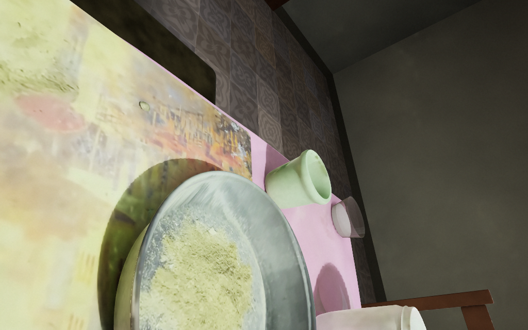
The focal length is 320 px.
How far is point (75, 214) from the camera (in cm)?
21.8
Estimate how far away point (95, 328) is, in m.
0.205
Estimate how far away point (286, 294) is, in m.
0.355
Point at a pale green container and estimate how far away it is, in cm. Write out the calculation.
Position in the image: (305, 189)
Endpoints: (286, 163), (311, 204)
Span in pixels = √((311 - 286)² + (204 - 163)²) = 48 px
Physical span ≈ 6.5 cm
Distance = focal length · physical span / span in pixels = 320 · 6.5 / 48 = 43.3 cm
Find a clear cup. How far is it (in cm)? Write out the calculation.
Position in the image: (342, 210)
Endpoints: (341, 201), (353, 237)
Span in pixels = √((353 - 341)² + (237 - 201)²) = 38 px
Physical span ≈ 7.2 cm
Distance = focal length · physical span / span in pixels = 320 · 7.2 / 38 = 60.6 cm
